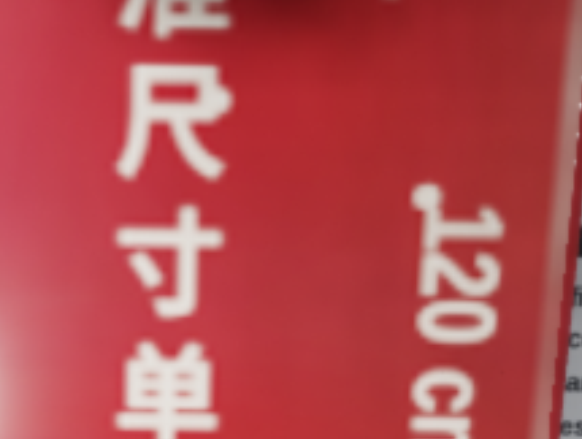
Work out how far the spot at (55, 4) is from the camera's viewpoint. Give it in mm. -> 151 mm
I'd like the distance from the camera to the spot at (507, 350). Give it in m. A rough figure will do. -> 0.17 m
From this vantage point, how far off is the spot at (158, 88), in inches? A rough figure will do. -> 6 in
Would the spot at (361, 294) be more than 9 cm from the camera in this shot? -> Yes
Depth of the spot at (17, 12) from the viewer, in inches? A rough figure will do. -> 6 in
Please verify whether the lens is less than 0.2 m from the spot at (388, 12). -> Yes
